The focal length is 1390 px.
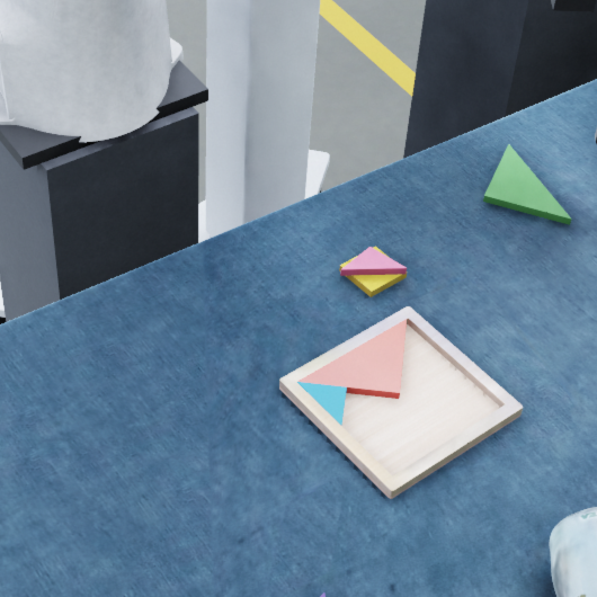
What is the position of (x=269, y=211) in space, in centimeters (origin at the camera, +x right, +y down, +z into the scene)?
(-3.1, -9.3, 148.0)

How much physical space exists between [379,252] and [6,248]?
1.366 ft

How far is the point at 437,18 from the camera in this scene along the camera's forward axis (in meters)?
1.44

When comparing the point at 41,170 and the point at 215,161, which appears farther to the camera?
the point at 215,161

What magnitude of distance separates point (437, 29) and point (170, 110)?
0.41 metres

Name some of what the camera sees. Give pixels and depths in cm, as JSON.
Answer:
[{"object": "tangram tray", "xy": [410, 431], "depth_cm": 91.5}]

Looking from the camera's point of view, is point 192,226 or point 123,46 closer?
point 123,46

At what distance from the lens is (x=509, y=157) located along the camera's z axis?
3.641 feet

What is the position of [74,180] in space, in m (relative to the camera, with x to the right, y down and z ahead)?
(-0.180, -0.095, 1.108)

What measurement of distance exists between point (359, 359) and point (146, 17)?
336mm

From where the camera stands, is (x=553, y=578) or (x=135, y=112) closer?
(x=553, y=578)

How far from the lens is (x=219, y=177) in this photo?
147.7cm

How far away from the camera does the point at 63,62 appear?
1.06 meters

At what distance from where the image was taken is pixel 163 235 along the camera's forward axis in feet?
3.98

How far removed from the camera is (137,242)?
120.0cm

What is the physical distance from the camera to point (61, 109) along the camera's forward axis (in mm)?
1084

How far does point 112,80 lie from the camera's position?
1078 millimetres

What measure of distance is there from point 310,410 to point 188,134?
0.33 m
